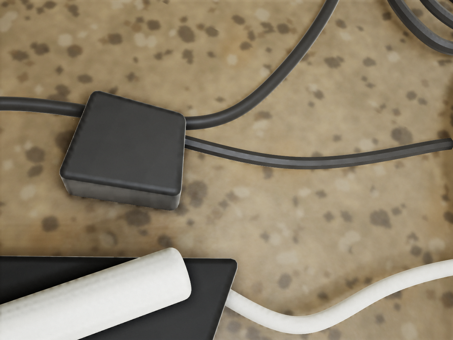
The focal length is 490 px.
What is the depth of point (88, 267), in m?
0.160
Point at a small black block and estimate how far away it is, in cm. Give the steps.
Pixel: (105, 137)
Edges: (71, 140), (183, 158)
Size in pixels = sqrt((183 - 71)^2 + (158 - 140)^2) = 113 px
True size ≈ 4.3 cm
Distance from the camera = focal length * true size / size in pixels = 490 * 4.3 / 113 = 18.6 cm
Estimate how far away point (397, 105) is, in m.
0.245
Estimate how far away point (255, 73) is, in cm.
24.0
